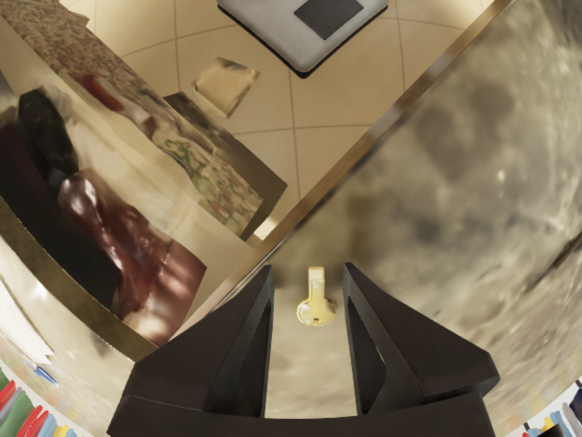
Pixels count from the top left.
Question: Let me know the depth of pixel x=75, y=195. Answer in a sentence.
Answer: Pixel x=75, y=195 lies at roughly 33.0 cm from the camera.

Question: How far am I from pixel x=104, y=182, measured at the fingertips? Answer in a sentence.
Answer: The gap from the gripper tips to pixel x=104, y=182 is around 43.2 cm.

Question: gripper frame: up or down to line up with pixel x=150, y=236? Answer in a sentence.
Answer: In gripper coordinates, the vertical direction toward pixel x=150, y=236 is down.

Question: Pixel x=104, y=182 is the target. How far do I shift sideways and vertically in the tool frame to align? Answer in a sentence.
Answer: The sideways and vertical offset from the gripper's axis to pixel x=104, y=182 is 33.5 cm left and 5.6 cm down.

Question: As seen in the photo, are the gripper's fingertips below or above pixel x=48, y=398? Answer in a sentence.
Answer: The gripper's fingertips appear above pixel x=48, y=398 in the photo.

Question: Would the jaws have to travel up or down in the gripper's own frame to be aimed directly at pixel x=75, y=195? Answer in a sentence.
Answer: For pointing at pixel x=75, y=195, the required vertical shift in the tool frame is down.

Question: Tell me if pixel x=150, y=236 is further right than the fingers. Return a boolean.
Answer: False

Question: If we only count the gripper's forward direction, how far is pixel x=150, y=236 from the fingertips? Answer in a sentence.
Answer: The axial distance from the jaws to pixel x=150, y=236 is 23.7 cm.

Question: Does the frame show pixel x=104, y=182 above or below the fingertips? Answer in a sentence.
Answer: In the frame, pixel x=104, y=182 is above the fingertips.

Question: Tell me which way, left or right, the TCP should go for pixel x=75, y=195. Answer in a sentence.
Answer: The side of the gripper that pixel x=75, y=195 is on is the left.

